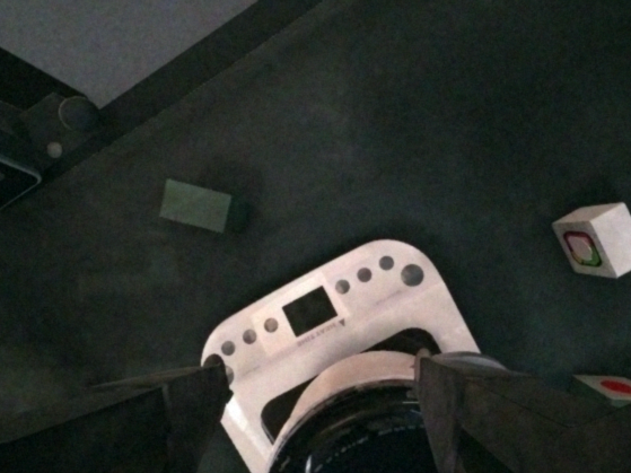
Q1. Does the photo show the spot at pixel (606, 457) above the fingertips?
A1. no

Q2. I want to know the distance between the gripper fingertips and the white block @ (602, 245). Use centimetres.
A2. about 18.6 cm

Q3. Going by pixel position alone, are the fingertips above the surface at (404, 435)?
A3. yes

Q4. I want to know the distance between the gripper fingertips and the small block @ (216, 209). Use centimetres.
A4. about 13.2 cm

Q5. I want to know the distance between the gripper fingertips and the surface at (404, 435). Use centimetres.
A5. about 5.7 cm

